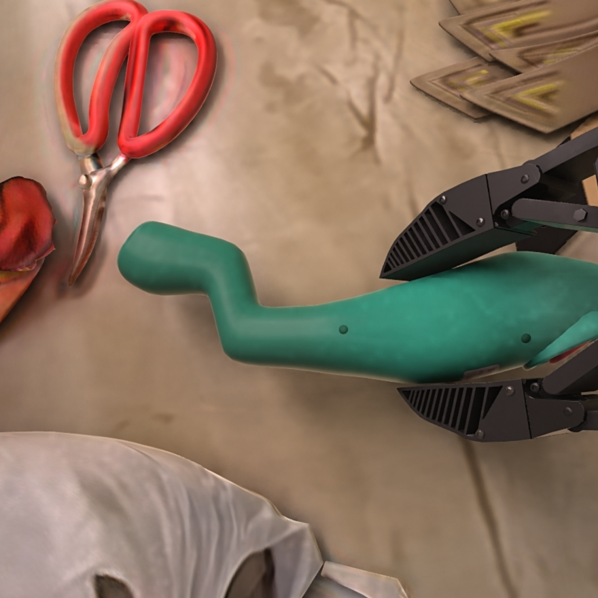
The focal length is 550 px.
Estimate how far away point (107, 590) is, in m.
0.205
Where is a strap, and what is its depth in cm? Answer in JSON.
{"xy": [579, 93], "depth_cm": 28.0}
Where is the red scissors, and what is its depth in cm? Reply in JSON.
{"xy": [119, 10], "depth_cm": 35.0}
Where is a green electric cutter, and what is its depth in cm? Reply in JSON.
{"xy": [547, 298], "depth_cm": 22.9}
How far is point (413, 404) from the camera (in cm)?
24.5
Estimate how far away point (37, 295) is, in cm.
35.6
